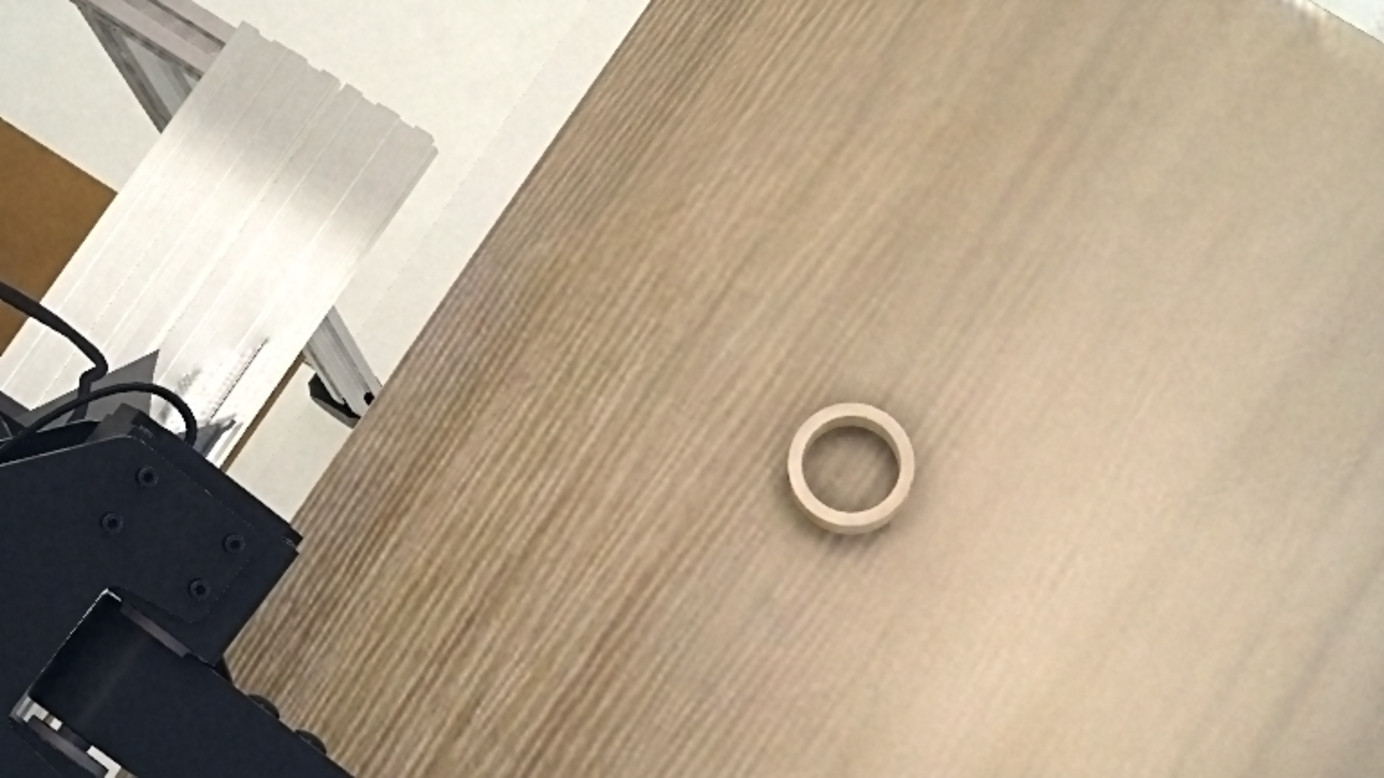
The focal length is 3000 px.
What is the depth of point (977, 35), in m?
1.016
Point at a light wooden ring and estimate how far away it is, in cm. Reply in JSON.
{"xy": [905, 451], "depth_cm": 96.7}
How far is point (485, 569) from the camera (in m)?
0.978
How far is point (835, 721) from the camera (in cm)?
96.3
